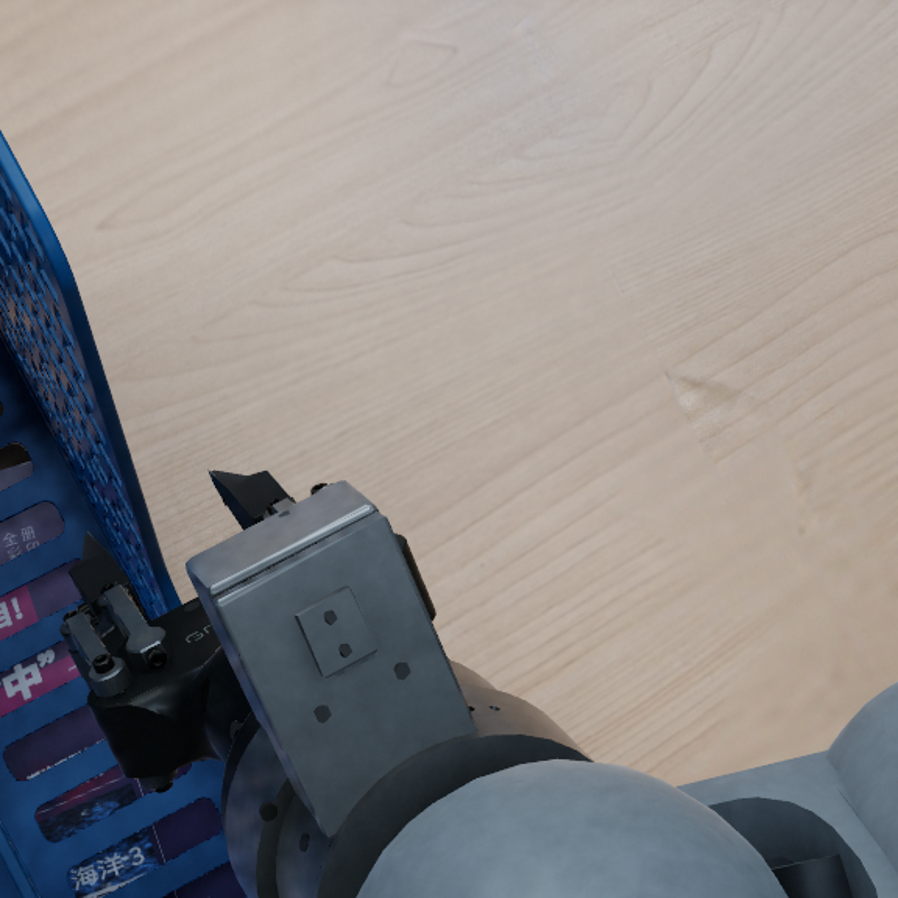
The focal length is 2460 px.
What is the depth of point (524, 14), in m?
0.96
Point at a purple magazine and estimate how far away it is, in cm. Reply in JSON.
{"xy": [167, 844], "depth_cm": 86.4}
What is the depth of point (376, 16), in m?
0.95
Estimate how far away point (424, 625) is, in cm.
50.5
